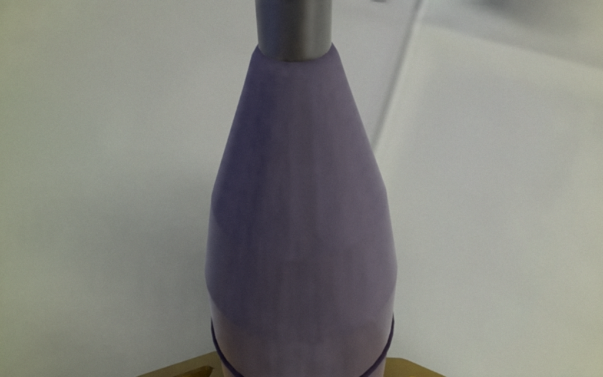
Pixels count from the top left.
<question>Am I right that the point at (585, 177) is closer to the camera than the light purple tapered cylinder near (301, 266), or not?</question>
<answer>nope</answer>
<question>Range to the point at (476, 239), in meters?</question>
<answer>I'd estimate 0.213 m.</answer>
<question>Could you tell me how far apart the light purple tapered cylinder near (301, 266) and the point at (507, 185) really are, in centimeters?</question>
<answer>I'd say 19.4 cm.</answer>
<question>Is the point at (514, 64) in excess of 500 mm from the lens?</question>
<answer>nope</answer>
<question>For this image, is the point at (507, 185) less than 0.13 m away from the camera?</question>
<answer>nope</answer>
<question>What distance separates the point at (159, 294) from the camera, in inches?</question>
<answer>It's about 7.9 in away.</answer>
